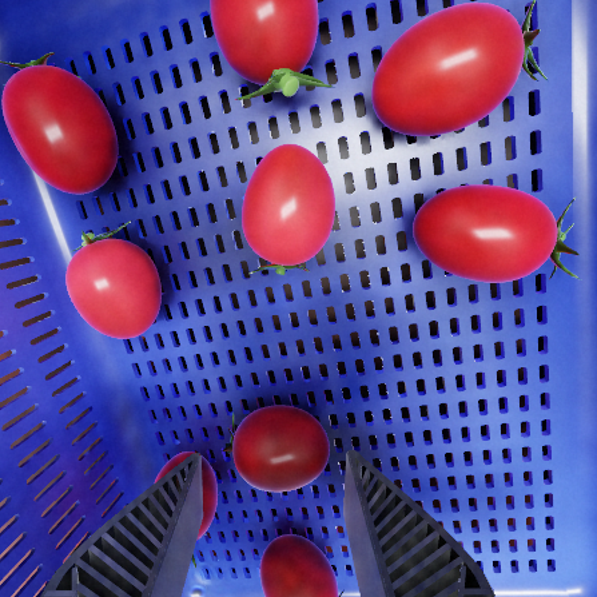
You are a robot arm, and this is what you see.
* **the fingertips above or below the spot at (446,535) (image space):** above
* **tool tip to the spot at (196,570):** 104 millimeters
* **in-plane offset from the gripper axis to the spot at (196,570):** 42 millimeters to the left, 90 millimeters down
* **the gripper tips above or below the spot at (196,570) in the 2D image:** above
